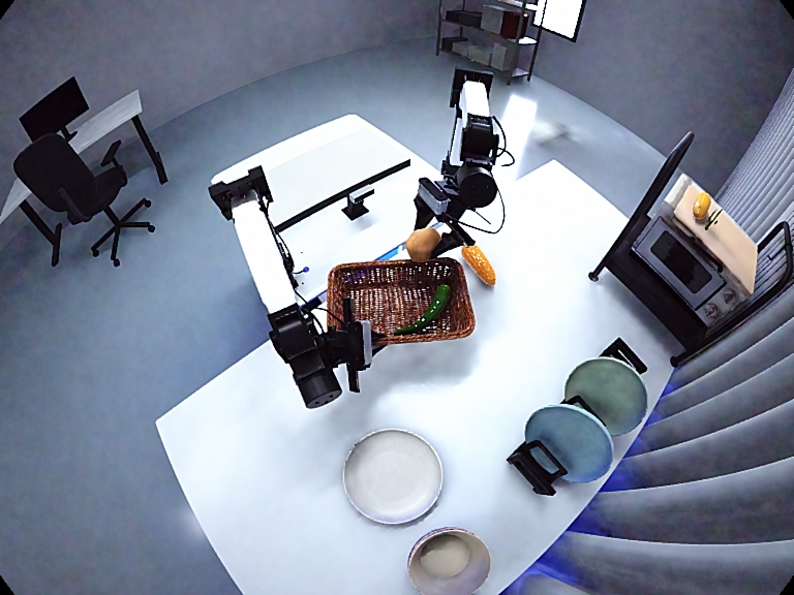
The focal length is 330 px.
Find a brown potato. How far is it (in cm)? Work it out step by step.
Position in the image: (423, 243)
Edge pixels: (423, 228), (423, 262)
Span in the image = 262 - 228 = 34 px
True span ≈ 6.7 cm
Depth = focal length × true span / span in the image = 330 × 6.7 / 34 = 65.0 cm
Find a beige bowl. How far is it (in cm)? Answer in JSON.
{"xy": [439, 553], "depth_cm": 49.0}
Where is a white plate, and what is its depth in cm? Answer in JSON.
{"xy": [404, 490], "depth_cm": 58.3}
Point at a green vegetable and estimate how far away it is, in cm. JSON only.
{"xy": [438, 299], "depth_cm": 68.2}
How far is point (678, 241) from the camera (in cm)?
60.5
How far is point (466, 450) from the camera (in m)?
0.63
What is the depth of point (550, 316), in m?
0.79
